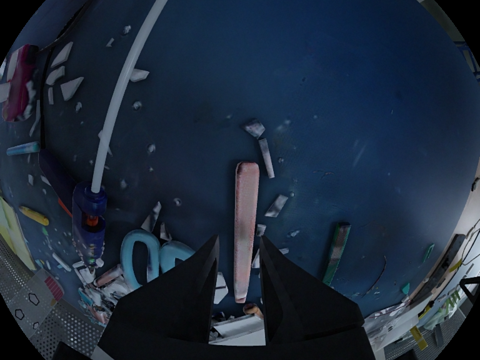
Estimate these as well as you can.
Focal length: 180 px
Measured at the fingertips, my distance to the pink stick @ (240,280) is 2.0 inches.
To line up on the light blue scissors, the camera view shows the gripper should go down.
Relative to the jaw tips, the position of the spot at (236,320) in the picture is lower.
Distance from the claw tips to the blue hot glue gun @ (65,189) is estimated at 6.0 inches.
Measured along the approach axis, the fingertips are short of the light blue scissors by 0.3 inches.
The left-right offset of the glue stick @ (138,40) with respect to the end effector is 2.4 inches left.
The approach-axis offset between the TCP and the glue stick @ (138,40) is 0.6 inches.
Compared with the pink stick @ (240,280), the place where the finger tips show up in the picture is higher.
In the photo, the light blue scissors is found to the left of the gripper.
